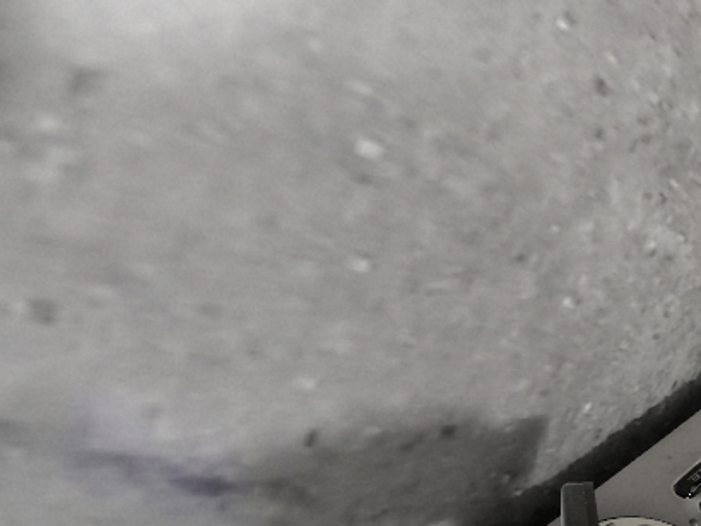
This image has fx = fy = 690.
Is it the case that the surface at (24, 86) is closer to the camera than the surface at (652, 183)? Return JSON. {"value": true}
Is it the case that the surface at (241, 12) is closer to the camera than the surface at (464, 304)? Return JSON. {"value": true}
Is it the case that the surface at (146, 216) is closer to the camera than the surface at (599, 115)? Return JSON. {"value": true}
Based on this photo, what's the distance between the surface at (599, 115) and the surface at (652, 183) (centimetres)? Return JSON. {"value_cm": 3.3}
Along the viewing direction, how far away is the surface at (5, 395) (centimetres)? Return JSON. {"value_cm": 9.9}
